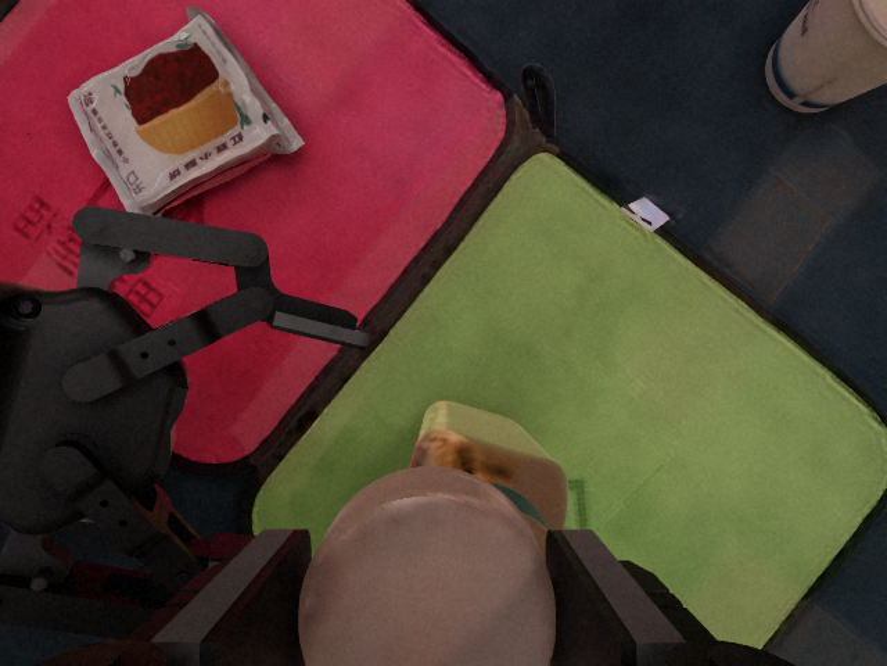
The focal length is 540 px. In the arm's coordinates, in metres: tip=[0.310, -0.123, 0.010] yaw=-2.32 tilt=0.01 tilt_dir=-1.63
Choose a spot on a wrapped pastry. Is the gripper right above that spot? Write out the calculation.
Wrapped pastry: pixel (148, 115)
Going straight down, the gripper lands at: (434, 470)
Error right in the image ≈ -0.159 m
Error up in the image ≈ 0.168 m
Image right, in the arm's axes = (cos(yaw), sin(yaw)) = (cos(-2.32), sin(-2.32)) = (-0.681, -0.732)
Image up, in the arm's axes = (-sin(yaw), cos(yaw)) = (0.732, -0.681)
Move = error right × image right + error up × image up = -0.159 × (-0.681, -0.732) + 0.168 × (0.732, -0.681) = (0.231, 0.002) m
Target = tip + move = (0.310, -0.123) + (0.231, 0.002) = (0.541, -0.121) m
Length of the move = √(0.231² + 0.002²) = 0.231 m
Lined up (within 0.02 m)? 0.231 ≥ 0.02, so no
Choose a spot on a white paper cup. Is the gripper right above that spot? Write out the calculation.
White paper cup: pixel (826, 68)
Going straight down, the gripper lands at: (434, 470)
Error right in the image ≈ 0.202 m
Error up in the image ≈ 0.187 m
Image right, in the arm's axes = (cos(yaw), sin(yaw)) = (cos(-2.32), sin(-2.32)) = (-0.681, -0.732)
Image up, in the arm's axes = (-sin(yaw), cos(yaw)) = (0.732, -0.681)
Move = error right × image right + error up × image up = 0.202 × (-0.681, -0.732) + 0.187 × (0.732, -0.681) = (-0.001, -0.275) m
Target = tip + move = (0.310, -0.123) + (-0.001, -0.275) = (0.309, -0.398) m
Length of the move = √((-0.001)² + (-0.275)²) = 0.275 m
Lined up (within 0.02 m)? 0.275 ≥ 0.02, so no
